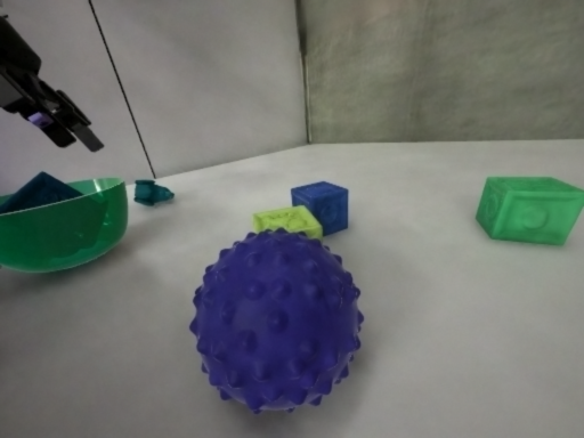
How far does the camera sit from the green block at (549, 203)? 19.4 centimetres
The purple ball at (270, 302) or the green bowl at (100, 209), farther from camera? the green bowl
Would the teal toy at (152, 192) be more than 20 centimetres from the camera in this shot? yes
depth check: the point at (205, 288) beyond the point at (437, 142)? no
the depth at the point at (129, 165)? 67.3 centimetres
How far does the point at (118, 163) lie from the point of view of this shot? 65.1 centimetres
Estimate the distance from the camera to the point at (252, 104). 95.4 centimetres
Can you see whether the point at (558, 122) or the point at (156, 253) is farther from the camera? the point at (558, 122)
